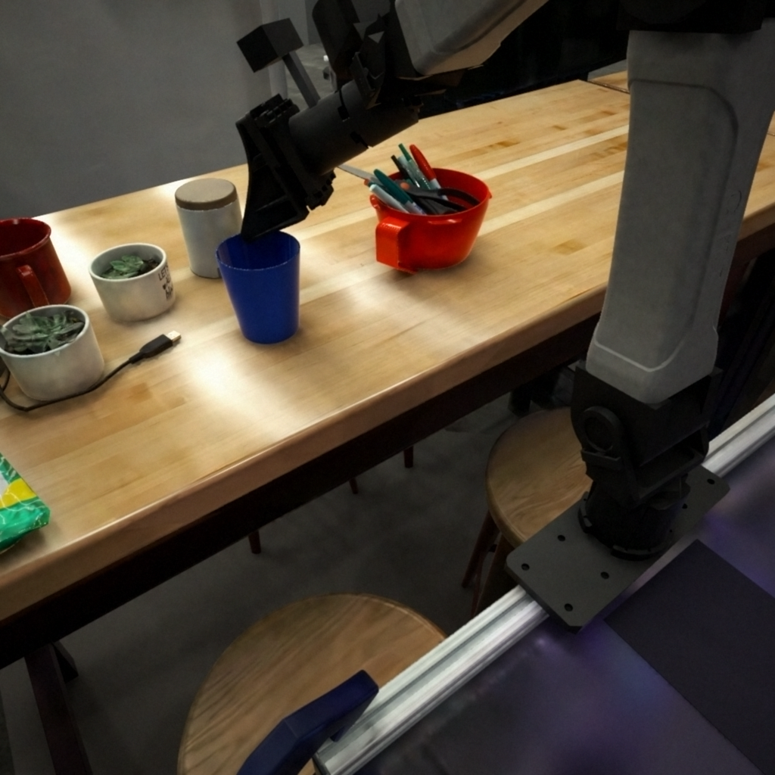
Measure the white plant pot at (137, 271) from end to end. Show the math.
Physical size ≈ 7.7 cm
Endpoints: (97, 292), (170, 273)
Size in the image = sqrt((170 - 97)^2 + (292 - 273)^2) = 75 px
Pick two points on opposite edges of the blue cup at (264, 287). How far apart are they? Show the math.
Physical size ≈ 7.2 cm
Endpoints: (225, 287), (299, 287)
Size in the image = 299 - 225 = 74 px
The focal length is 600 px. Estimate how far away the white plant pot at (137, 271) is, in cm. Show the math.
Depth = focal length * physical size / size in the image = 600 * 7.7 / 75 = 61.6 cm
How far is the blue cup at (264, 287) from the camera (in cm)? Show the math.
Depth = focal length * physical size / size in the image = 600 * 7.2 / 74 = 58.4 cm
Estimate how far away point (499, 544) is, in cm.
88.8
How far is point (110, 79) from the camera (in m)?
1.689
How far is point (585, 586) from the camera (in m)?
0.428
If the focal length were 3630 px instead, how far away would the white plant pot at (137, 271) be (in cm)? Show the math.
Depth = focal length * physical size / size in the image = 3630 * 7.7 / 75 = 372.7 cm
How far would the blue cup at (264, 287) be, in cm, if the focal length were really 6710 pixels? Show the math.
Depth = focal length * physical size / size in the image = 6710 * 7.2 / 74 = 652.9 cm
